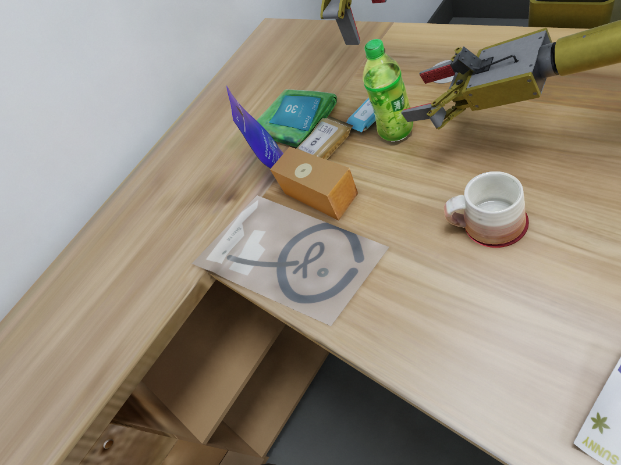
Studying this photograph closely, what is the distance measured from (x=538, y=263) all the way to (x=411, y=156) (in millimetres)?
291

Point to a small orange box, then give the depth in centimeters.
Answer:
(306,178), 74.0 centimeters

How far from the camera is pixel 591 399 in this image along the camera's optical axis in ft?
1.64

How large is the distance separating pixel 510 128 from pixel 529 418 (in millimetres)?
469

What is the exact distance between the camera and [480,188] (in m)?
0.64

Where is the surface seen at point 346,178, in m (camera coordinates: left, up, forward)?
(-0.062, 0.094, 0.722)

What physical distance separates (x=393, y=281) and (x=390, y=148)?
0.28 m

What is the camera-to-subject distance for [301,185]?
742 mm

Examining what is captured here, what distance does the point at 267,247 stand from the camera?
30.87 inches

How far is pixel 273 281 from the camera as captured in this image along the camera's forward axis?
740 millimetres

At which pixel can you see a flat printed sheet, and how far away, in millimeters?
(277, 238), 788 millimeters

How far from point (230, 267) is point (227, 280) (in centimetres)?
2.5

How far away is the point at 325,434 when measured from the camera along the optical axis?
1.32 metres

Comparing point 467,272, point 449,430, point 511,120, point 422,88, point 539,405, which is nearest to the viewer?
point 539,405

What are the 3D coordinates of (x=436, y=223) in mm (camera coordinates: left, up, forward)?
(-205, 15, 689)

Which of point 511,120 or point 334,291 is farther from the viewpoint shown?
point 511,120

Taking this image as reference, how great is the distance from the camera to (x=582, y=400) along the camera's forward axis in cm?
50.0

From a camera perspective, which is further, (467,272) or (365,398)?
(365,398)

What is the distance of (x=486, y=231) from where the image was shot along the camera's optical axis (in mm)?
609

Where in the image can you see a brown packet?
[333,131]

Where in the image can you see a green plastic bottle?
(380,89)
